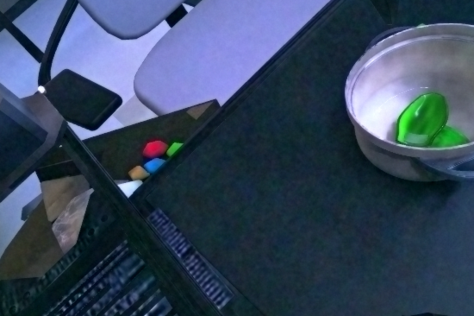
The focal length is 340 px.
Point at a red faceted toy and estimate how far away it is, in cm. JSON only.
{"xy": [157, 148], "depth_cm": 51.3}
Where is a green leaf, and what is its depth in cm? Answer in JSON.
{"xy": [430, 121], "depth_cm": 27.6}
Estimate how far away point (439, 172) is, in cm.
21.9
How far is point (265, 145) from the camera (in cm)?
34.2
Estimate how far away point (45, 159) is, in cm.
42.4
